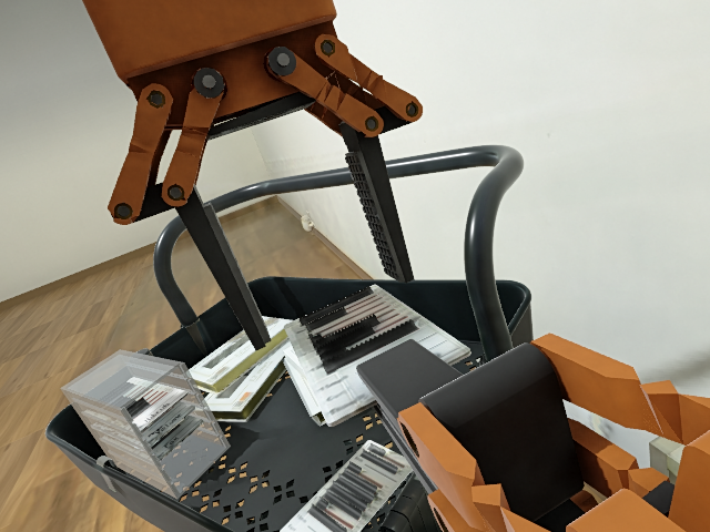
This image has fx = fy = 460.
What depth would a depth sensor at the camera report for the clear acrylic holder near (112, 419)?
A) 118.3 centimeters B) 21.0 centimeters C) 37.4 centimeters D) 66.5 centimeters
C

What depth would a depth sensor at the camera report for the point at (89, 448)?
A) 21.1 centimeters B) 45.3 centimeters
B

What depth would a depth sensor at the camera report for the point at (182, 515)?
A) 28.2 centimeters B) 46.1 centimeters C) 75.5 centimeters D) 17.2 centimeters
A

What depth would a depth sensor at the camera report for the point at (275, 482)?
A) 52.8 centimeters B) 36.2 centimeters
B

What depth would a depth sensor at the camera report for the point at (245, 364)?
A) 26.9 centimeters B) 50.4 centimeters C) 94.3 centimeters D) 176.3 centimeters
B

